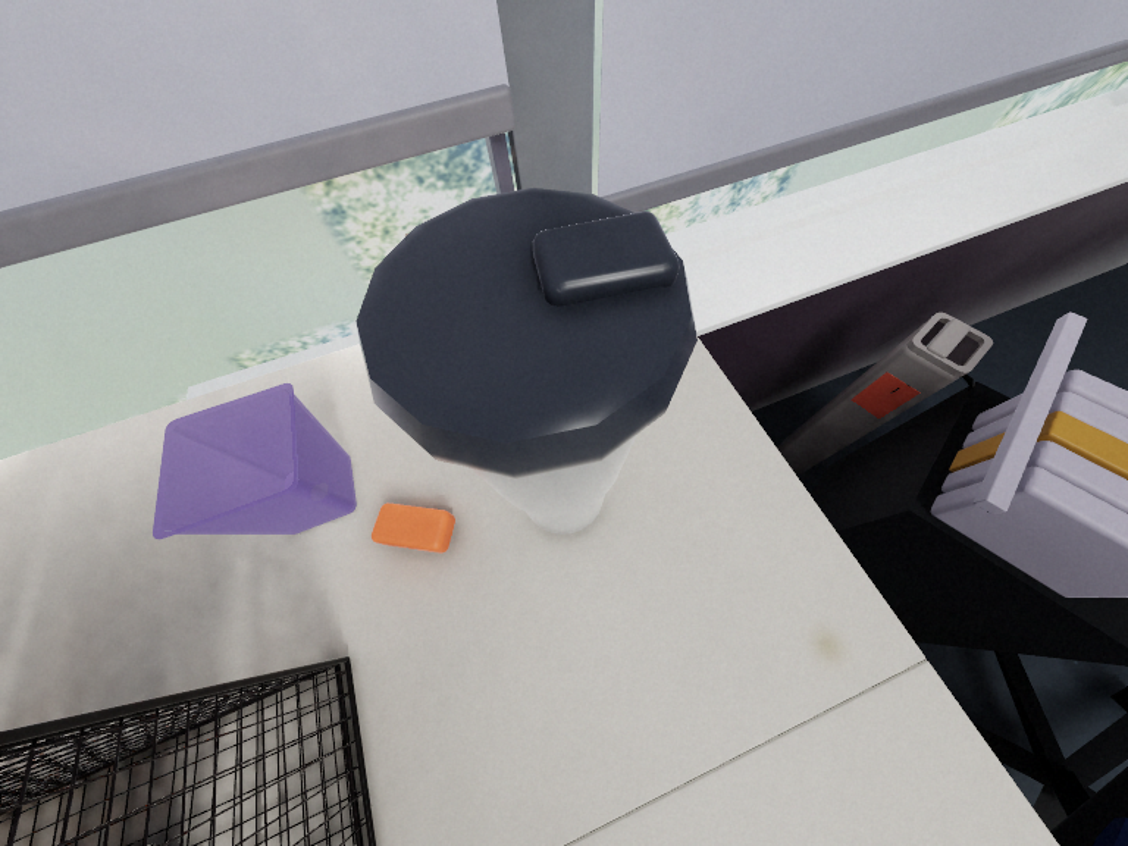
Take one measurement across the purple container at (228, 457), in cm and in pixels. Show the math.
True size ≈ 9.2 cm
Edges: (250, 395), (255, 534)
Size in pixels = √((255 - 250)² + (534 - 395)²) = 139 px
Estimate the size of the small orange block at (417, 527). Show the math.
True size ≈ 5.3 cm
Edges: (376, 522), (452, 533)
Size in pixels = √((452 - 376)² + (533 - 522)²) = 77 px
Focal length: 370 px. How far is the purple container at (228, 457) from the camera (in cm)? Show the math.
Distance from the camera = focal length · true size / size in pixels = 370 · 9.2 / 139 = 24.5 cm
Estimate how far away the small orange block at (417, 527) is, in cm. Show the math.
Distance from the camera = focal length · true size / size in pixels = 370 · 5.3 / 77 = 25.5 cm
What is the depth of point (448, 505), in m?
0.284
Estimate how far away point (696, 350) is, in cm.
33.6
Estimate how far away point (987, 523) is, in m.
0.505
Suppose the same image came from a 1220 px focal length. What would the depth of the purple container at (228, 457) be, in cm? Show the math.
Distance from the camera = focal length · true size / size in pixels = 1220 · 9.2 / 139 = 80.7 cm
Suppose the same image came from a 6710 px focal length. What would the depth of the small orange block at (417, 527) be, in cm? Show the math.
Distance from the camera = focal length · true size / size in pixels = 6710 · 5.3 / 77 = 461.9 cm
